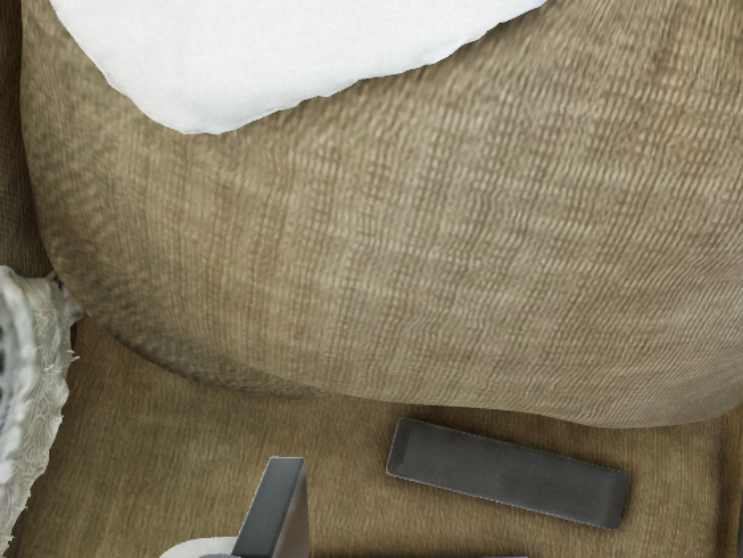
* **Cam-frame TCP up/down to face the spot at column 650, row 152:** Up
* **Cam-frame TCP up/down to face the spot at column 104, row 145:** Up
* **lateral correction for the spot at column 104, row 145:** Left
* **remaining end effector advance to the spot at column 104, row 145:** 31 cm
